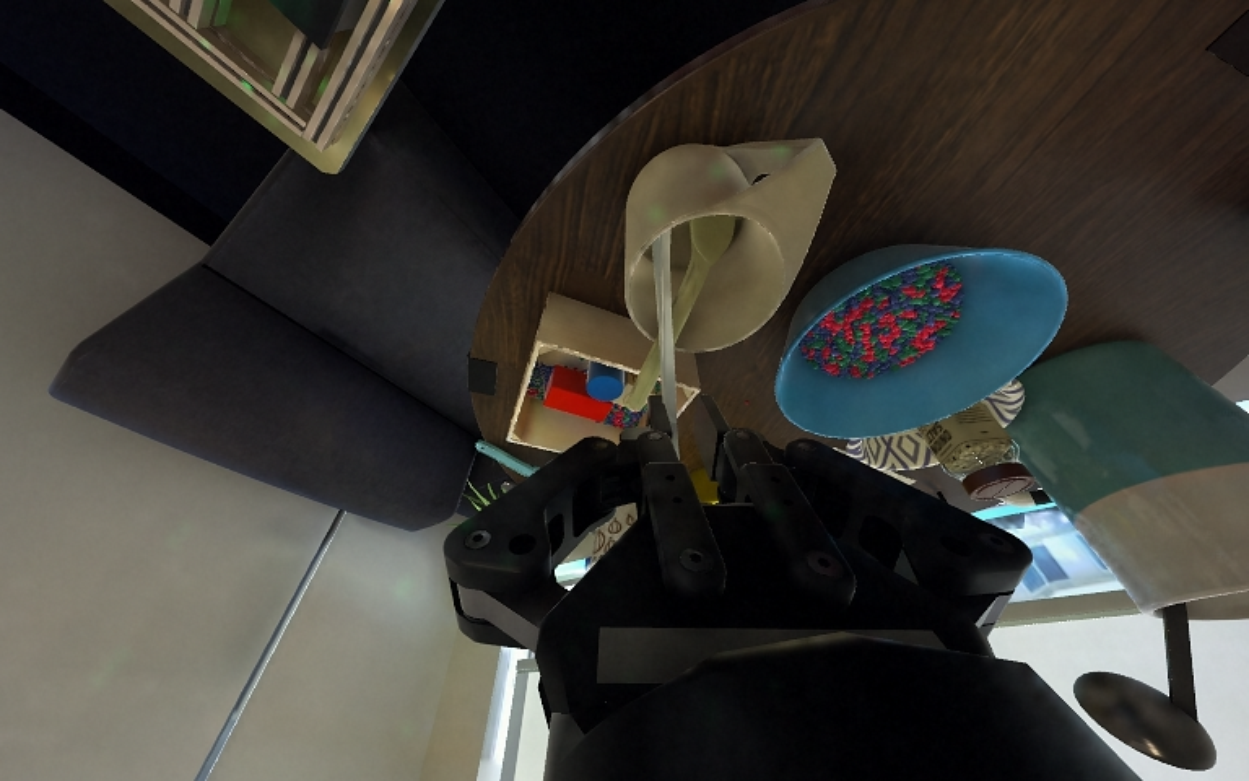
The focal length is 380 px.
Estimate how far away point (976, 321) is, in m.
0.284
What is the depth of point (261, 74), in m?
0.396
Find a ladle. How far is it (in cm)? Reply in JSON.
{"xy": [1175, 746], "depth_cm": 25.6}
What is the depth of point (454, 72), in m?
0.996
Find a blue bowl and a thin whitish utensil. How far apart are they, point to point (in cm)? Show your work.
Blue bowl: at (1002, 344), depth ~ 27.5 cm
Thin whitish utensil: at (667, 371), depth ~ 16.7 cm
Gap in the image plane ~ 25.8 cm
Depth gap = 27.5 - 16.7 = 10.8 cm
Total distance = sqrt(gap in the image plane**2 + depth gap**2) = sqrt(25.8**2 + 10.8**2) = 28.0 cm
